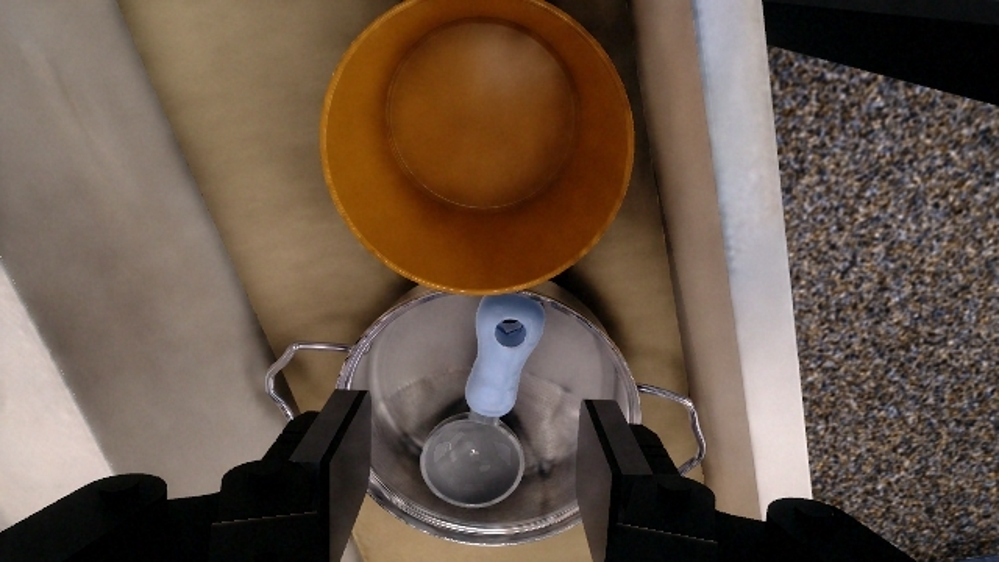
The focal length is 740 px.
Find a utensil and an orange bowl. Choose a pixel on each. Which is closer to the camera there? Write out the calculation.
Utensil: pixel (458, 465), depth ≈ 27.4 cm
Orange bowl: pixel (515, 181), depth ≈ 23.6 cm
Compare the depths: 23.6 < 27.4
Closer to the camera: orange bowl
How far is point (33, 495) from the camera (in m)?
0.173
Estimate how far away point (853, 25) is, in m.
0.445
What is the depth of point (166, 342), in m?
0.205
